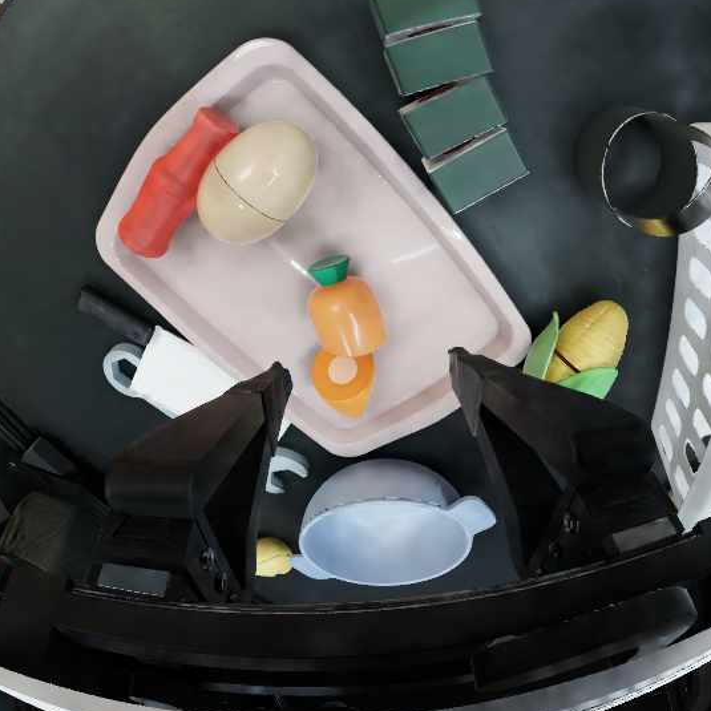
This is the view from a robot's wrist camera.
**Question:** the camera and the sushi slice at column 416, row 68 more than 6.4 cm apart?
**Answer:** yes

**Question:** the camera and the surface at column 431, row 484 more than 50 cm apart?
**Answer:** no

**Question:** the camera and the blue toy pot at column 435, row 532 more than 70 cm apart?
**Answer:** no

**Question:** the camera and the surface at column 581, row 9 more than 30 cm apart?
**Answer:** no

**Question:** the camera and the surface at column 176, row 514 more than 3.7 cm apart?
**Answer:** yes

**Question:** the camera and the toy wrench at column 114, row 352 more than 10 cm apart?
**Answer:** yes

